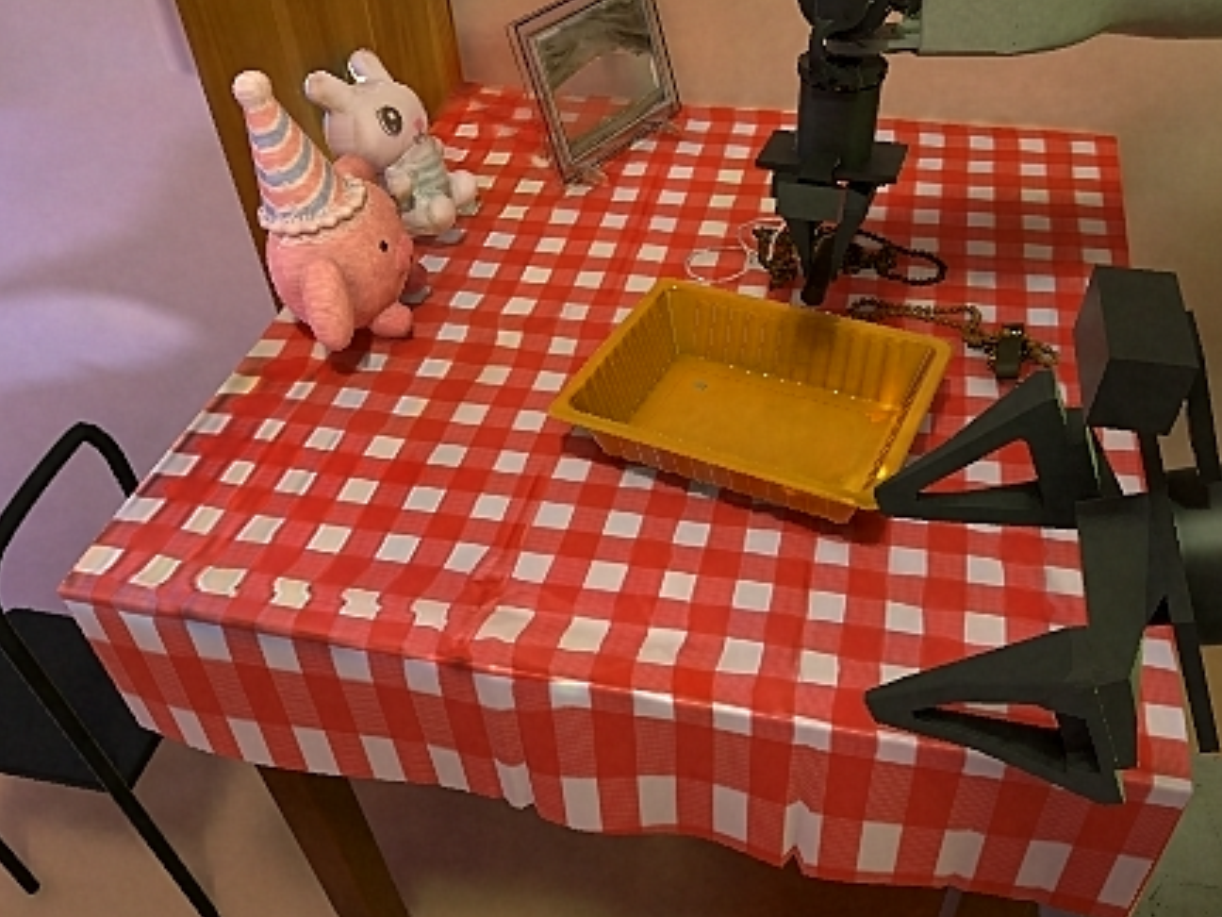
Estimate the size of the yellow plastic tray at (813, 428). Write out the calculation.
Real span ≈ 25.8 cm
Opposite edges: (602, 344), (913, 437)
Span in pixels = √((913 − 602)² + (437 − 344)²) = 325 px
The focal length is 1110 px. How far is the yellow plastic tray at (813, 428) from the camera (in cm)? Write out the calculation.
Depth = focal length × real span / span in pixels = 1110 × 25.8 / 325 = 88.1 cm
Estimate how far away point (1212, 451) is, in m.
0.313
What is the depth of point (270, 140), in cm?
89.1
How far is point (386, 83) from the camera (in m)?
1.058
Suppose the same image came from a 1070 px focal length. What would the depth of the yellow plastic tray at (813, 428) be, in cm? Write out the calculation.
Depth = focal length × real span / span in pixels = 1070 × 25.8 / 325 = 84.9 cm
